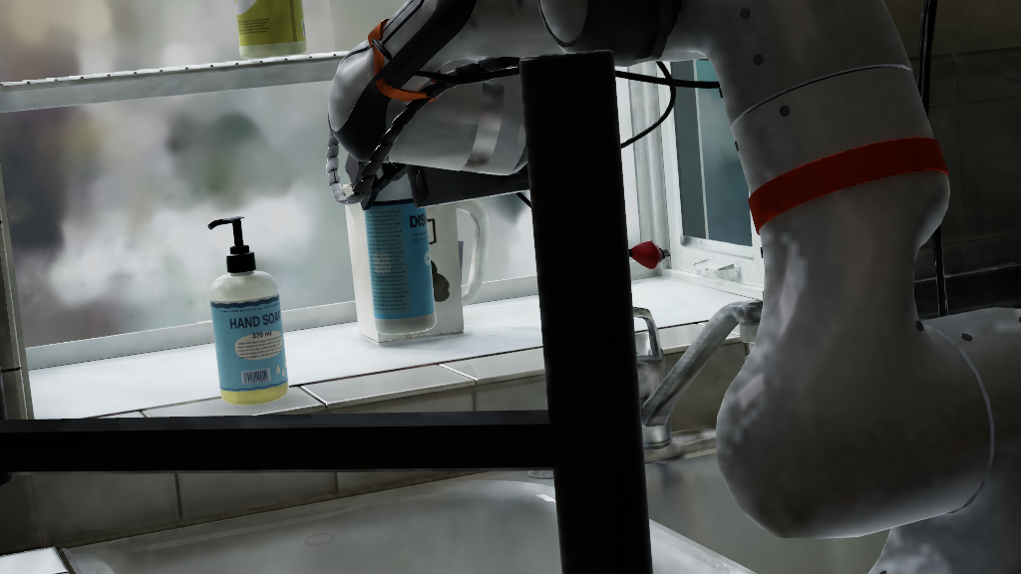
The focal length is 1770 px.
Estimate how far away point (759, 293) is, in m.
2.068
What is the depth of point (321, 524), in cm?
167.1
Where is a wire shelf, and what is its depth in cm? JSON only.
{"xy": [187, 85], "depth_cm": 181.1}
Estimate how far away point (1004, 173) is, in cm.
197.0
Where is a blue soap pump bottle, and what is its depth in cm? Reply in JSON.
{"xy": [234, 318], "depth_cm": 170.7}
